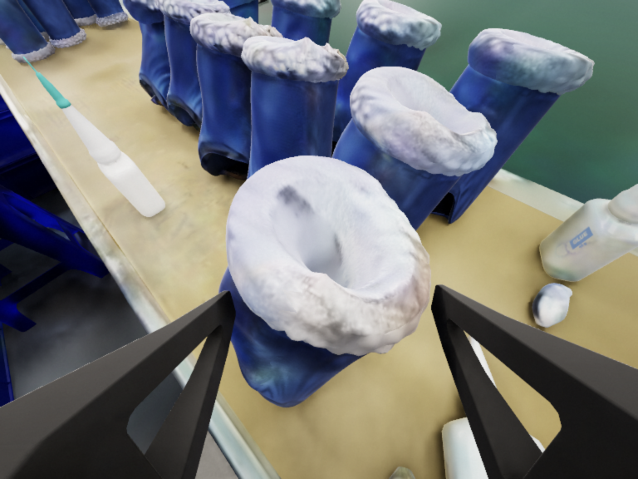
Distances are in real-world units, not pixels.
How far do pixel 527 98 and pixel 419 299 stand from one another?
0.196 meters

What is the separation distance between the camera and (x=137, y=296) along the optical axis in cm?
26.5

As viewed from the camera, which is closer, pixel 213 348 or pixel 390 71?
pixel 213 348

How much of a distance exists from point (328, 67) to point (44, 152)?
499 mm

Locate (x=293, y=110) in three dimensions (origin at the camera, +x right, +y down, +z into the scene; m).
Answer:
(-0.021, -0.106, 0.214)

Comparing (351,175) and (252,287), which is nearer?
(252,287)

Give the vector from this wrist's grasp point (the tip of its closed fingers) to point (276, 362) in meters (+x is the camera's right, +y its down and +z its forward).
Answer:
(-0.030, 0.044, 0.032)

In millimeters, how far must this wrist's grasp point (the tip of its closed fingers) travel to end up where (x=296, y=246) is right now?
30

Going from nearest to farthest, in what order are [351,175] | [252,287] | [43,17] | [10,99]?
1. [252,287]
2. [351,175]
3. [10,99]
4. [43,17]

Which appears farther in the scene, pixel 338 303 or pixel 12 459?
pixel 338 303

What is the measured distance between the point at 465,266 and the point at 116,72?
30.95 inches

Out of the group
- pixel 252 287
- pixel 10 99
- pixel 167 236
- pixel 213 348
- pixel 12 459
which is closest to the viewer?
pixel 12 459

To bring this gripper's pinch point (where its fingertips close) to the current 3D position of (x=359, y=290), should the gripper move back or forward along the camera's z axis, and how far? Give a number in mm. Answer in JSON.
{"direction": "back", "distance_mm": 20}

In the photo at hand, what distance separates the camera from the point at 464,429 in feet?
0.544

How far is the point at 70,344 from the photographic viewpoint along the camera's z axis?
1.053 m

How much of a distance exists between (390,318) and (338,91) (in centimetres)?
27.8

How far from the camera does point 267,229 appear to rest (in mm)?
94

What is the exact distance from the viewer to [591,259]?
21.9 cm

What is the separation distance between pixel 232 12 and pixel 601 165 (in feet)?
1.793

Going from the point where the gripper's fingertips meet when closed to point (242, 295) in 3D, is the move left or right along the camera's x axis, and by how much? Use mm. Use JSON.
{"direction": "left", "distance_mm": 31}

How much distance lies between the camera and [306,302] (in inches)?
3.21

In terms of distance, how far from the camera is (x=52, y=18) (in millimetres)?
645

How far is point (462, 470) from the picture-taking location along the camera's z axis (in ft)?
0.511

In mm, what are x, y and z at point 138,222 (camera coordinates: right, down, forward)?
(-224, -21, 324)

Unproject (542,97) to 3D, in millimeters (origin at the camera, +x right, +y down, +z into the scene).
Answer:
(165, -104, 192)

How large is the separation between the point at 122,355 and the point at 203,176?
0.341 metres

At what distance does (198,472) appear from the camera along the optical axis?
0.651 m
